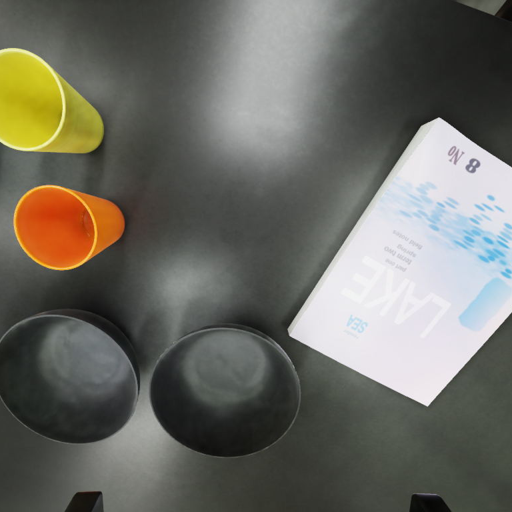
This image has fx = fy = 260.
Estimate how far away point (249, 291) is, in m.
0.331
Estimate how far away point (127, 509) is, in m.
0.416
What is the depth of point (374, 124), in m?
0.285
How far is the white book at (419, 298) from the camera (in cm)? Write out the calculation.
Physical span ≈ 27.7 cm
Edge pixels: (368, 376), (509, 165)
Span in pixels = sqrt((509 - 368)^2 + (376 - 165)^2) = 254 px
Distance = focal length * physical span / span in pixels = 260 * 27.7 / 254 = 28.4 cm
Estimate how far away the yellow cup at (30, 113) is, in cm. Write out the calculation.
Physical span ≈ 7.6 cm
Edge pixels: (3, 143), (63, 80)
Span in pixels = sqrt((63 - 3)^2 + (143 - 80)^2) = 87 px
Distance = focal length * physical span / span in pixels = 260 * 7.6 / 87 = 22.7 cm
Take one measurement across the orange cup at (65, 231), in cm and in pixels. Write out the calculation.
Physical span ≈ 7.8 cm
Edge pixels: (55, 269), (77, 191)
Span in pixels = sqrt((77 - 55)^2 + (269 - 191)^2) = 81 px
